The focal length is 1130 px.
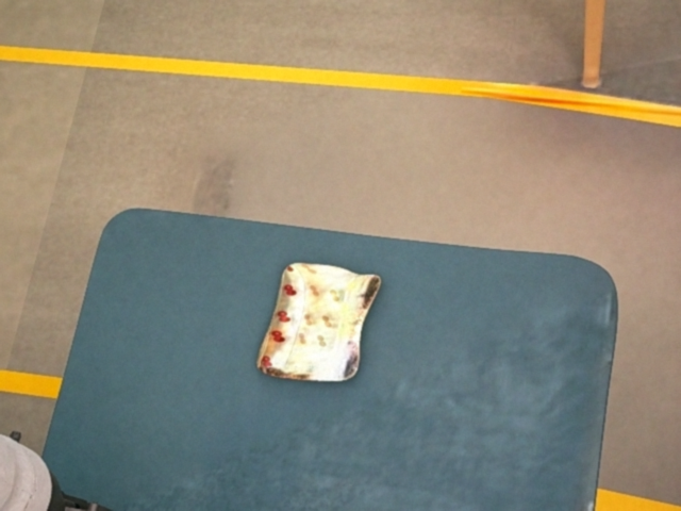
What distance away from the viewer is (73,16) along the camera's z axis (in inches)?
103.92

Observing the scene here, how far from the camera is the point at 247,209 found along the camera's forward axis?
2402 mm

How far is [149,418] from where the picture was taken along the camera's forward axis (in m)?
1.484

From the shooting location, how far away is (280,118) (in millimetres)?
2467

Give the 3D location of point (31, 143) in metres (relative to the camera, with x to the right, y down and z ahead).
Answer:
(-0.695, -0.252, 2.536)

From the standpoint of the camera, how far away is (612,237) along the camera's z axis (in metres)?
2.265

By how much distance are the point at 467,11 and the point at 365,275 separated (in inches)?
46.36

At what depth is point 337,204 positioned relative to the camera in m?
2.376

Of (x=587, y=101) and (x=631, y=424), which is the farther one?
(x=587, y=101)

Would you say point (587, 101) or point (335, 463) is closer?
point (335, 463)

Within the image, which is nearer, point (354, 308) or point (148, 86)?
point (354, 308)

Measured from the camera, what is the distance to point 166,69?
8.372 feet

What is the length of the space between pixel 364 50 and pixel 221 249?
1.065 metres

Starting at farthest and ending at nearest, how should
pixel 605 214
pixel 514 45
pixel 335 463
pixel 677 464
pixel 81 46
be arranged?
pixel 81 46, pixel 514 45, pixel 605 214, pixel 677 464, pixel 335 463

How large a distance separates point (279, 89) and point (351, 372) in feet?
3.851

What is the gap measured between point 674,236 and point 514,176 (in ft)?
1.123

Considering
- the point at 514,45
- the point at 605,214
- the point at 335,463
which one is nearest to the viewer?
the point at 335,463

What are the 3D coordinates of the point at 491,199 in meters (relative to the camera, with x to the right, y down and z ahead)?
(0.311, -0.115, 2.331)

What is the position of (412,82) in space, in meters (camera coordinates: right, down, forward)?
(0.156, -0.376, 2.452)

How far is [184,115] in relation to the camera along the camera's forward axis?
250.4cm

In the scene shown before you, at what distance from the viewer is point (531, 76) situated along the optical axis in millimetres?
2417

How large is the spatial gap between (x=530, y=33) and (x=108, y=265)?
1252 mm

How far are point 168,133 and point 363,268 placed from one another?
1100 millimetres
